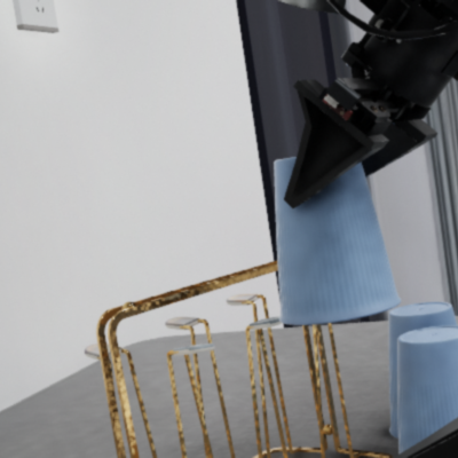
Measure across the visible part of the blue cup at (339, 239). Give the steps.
Real span ≈ 7.1 cm
Opposite edges: (277, 242), (383, 237)
Apparent span = √((383 − 277)² + (242 − 237)²) = 106 px
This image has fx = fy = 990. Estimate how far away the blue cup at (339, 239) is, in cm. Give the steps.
Distance = focal length × real span ÷ apparent span = 990 × 7.1 ÷ 106 = 66.3 cm
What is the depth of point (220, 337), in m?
1.438
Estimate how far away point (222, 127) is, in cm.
192.8
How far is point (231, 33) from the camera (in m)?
2.026
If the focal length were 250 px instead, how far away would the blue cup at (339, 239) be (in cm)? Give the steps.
Distance = focal length × real span ÷ apparent span = 250 × 7.1 ÷ 106 = 16.7 cm
